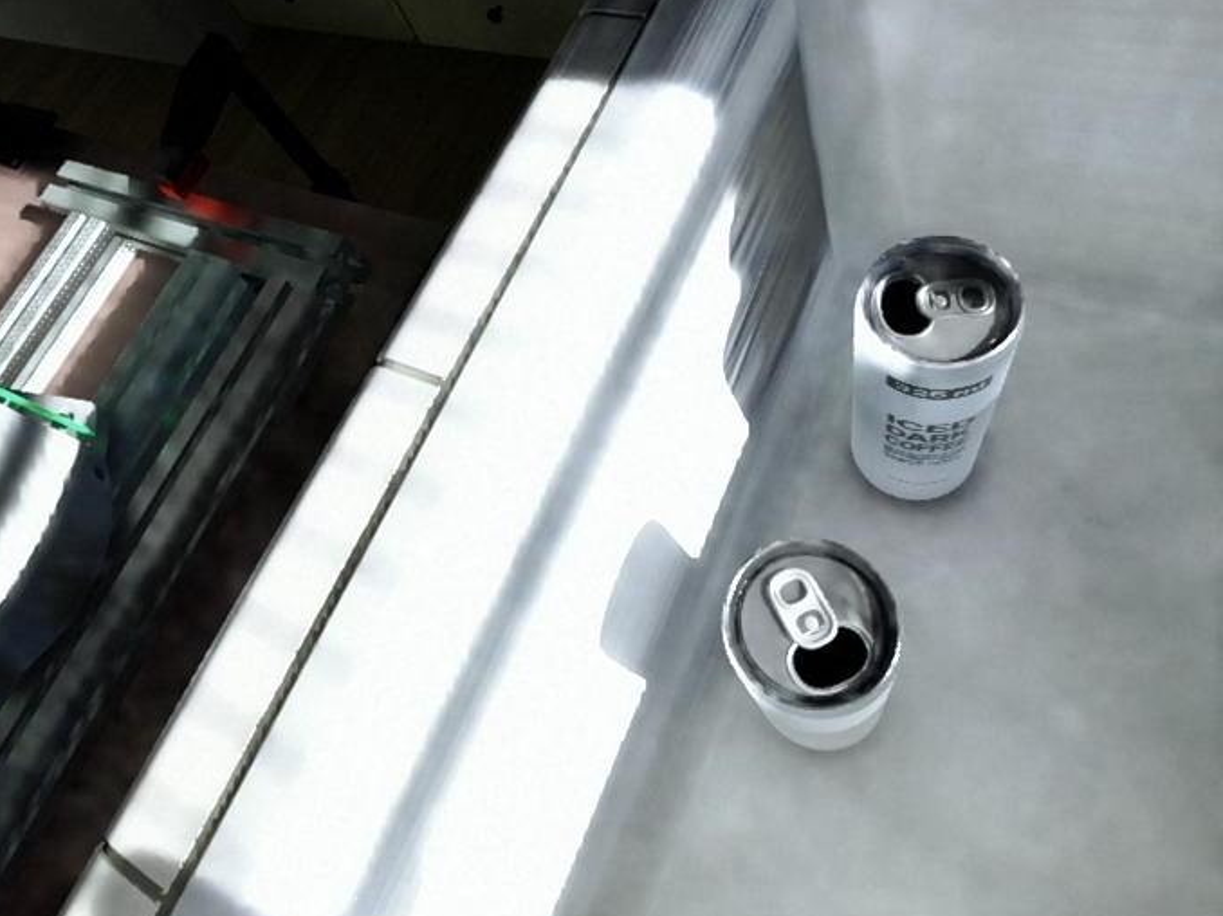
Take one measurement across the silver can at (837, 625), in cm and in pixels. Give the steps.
True size: about 5.5 cm
Opposite edges: (746, 686), (891, 590)
Size in pixels = sqrt((891 - 746)^2 + (686 - 590)^2) = 174 px
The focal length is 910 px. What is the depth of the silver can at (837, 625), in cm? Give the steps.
Depth = focal length * true size / size in pixels = 910 * 5.5 / 174 = 28.8 cm
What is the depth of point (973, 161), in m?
0.413
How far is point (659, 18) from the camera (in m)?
0.326
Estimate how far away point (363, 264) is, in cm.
57.1
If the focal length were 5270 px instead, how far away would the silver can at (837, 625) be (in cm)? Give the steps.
Depth = focal length * true size / size in pixels = 5270 * 5.5 / 174 = 166.6 cm
